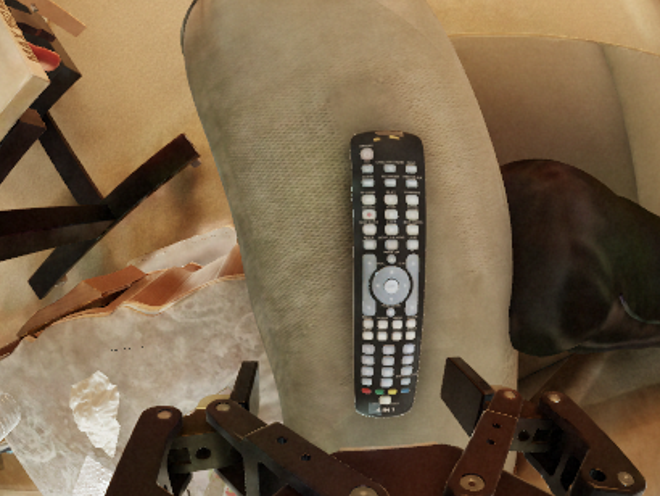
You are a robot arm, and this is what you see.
- Should the hand be moved left or right to match up with the black remote at (377, 176)?
= right
- Which way to the dark sofa pillow at (628, 271) from the tool tip, left or right?
= right
- Is the gripper going to be short of the dark sofa pillow at (628, 271) even after moving 0.02 m in the direction it points?
= Yes
- How much do I need to move up or down, in my own frame, to center the gripper on the dark sofa pillow at (628, 271) in metres? Digits only. Count up as positive.
= 0.050
- how far to strafe and how far to raise or lower to aim at the spot at (589, 179)
(in metres) Digits only. Count left and up as positive.
= (-0.251, 0.127)
- Forward distance along the approach axis, fingertips to the black remote at (377, 176) in metres? Digits only.
= 0.070
- Along the approach direction, how far must the gripper still advance to reach the spot at (395, 242) in metres? Digits only.
= 0.066
- wrist cam: the black remote at (377, 176) above or below the jaws' center line, how far
(in metres) Digits only. Use signs: + is up.
= 0.098
